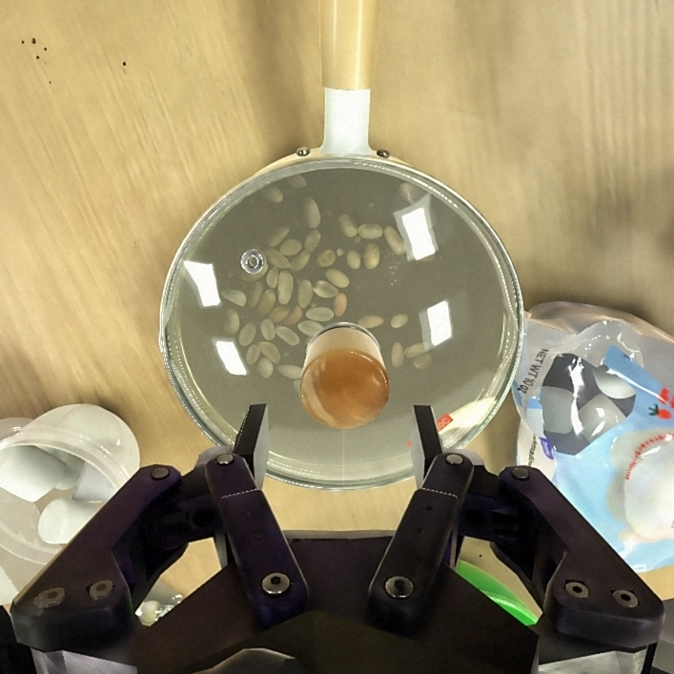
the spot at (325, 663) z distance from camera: 3.3 in
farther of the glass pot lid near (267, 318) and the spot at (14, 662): the spot at (14, 662)
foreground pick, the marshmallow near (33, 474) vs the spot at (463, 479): the spot at (463, 479)
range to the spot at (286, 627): 3.6 in
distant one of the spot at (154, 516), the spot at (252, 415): the spot at (252, 415)
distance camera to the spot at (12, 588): 14.9 in
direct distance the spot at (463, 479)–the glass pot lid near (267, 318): 4.9 in
